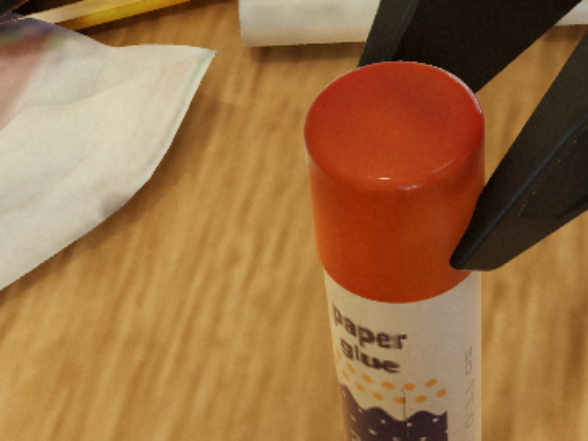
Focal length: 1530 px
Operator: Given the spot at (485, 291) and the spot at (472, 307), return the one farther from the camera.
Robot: The spot at (485, 291)
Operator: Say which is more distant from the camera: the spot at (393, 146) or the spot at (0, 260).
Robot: The spot at (0, 260)
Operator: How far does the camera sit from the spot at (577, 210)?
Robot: Around 24.0 centimeters
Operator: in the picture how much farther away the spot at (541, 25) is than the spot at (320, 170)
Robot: Around 4.4 centimeters
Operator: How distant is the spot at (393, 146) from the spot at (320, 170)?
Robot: Around 1.1 centimeters
